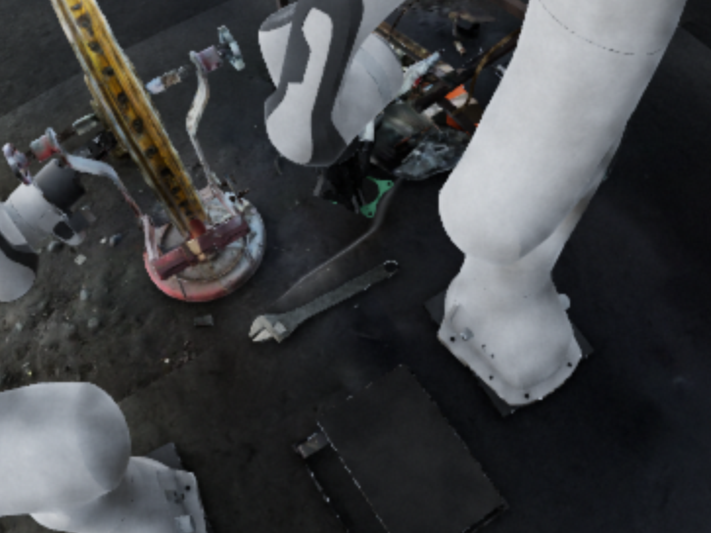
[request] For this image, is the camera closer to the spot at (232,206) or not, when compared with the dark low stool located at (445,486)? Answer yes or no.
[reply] no
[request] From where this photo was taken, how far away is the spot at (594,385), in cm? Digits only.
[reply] 76.3
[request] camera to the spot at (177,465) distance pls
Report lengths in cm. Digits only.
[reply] 72.2
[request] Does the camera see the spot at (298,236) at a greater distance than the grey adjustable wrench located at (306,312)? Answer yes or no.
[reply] yes
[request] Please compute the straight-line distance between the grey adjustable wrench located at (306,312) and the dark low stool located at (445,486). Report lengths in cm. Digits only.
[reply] 35.2
